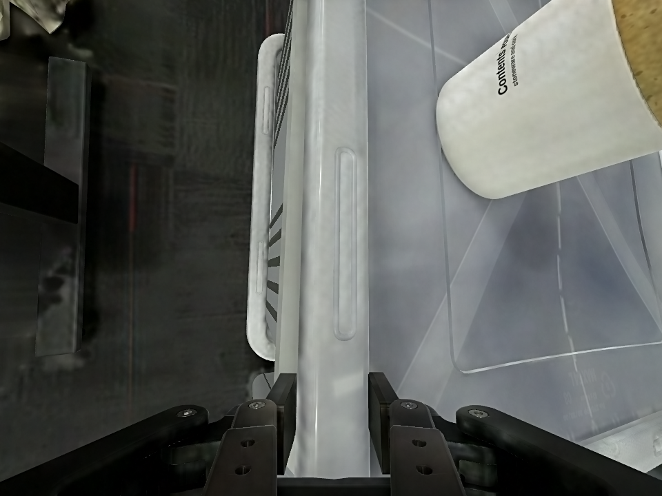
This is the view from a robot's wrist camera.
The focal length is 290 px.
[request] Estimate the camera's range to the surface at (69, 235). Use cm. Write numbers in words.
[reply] Fifty-nine centimetres
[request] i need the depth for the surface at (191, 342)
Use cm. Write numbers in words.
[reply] Seventy-one centimetres
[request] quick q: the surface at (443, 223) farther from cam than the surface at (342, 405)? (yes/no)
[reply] Yes
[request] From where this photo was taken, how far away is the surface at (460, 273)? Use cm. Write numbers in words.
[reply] Seventeen centimetres
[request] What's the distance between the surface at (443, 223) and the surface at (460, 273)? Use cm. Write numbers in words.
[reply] Three centimetres
